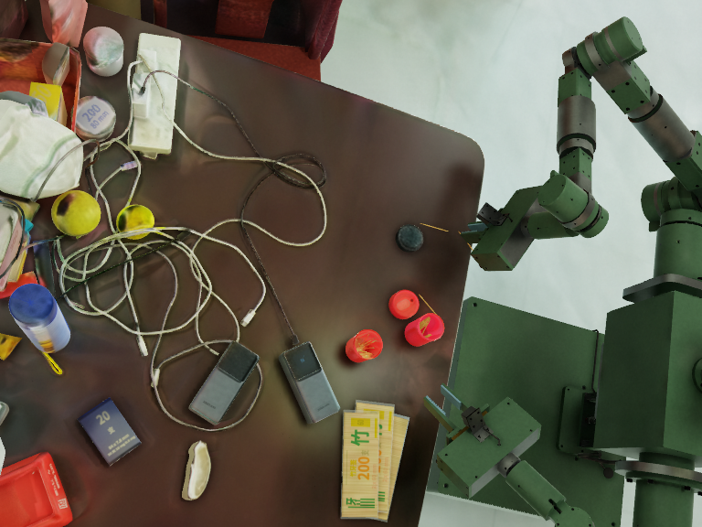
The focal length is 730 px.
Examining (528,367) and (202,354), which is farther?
(528,367)

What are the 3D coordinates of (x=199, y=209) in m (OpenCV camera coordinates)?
(-0.266, -0.096, 1.283)

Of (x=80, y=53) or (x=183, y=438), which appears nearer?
(x=183, y=438)

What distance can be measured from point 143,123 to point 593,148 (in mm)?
750

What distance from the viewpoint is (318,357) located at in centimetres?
127.0

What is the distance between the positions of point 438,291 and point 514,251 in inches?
8.83

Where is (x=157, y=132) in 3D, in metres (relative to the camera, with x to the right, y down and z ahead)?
(-0.335, -0.227, 1.262)

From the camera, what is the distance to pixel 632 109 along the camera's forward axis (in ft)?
4.129

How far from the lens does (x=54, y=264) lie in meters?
1.190

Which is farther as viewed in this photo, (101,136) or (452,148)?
(452,148)

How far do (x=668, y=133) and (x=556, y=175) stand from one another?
1.200 feet

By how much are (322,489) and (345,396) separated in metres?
0.160

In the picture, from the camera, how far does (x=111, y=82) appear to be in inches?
51.17

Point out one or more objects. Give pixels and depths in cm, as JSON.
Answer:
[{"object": "yellow-green fruit", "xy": [133, 213], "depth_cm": 120.1}, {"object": "dark blue small box", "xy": [117, 432], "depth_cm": 113.4}, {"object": "toothpick packet", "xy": [360, 483], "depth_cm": 121.7}, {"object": "grey power bank", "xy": [313, 392], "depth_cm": 120.0}, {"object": "white charging cable", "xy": [244, 323], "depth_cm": 124.6}]

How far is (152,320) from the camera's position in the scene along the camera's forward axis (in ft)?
3.981

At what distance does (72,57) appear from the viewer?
3.939 ft

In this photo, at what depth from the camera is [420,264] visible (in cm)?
136.4

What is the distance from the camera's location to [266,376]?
1239 millimetres
